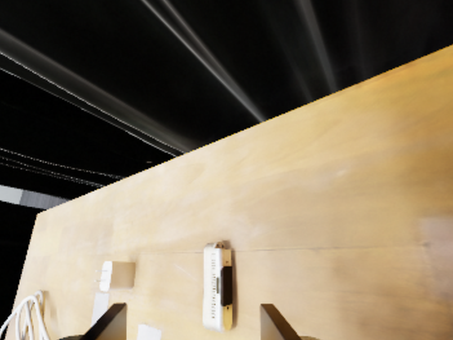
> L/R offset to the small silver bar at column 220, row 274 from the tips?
Right: 1.0in.
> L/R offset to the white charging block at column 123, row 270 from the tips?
Left: 4.4in.
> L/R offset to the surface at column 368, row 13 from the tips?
Right: 5.4in.
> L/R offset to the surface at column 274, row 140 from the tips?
Right: 3.5in.
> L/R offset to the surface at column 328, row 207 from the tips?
Right: 4.7in.
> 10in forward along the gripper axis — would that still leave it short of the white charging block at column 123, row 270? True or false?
False.
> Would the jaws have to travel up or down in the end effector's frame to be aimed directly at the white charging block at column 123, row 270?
Down.
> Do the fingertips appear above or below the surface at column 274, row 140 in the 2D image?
Below.
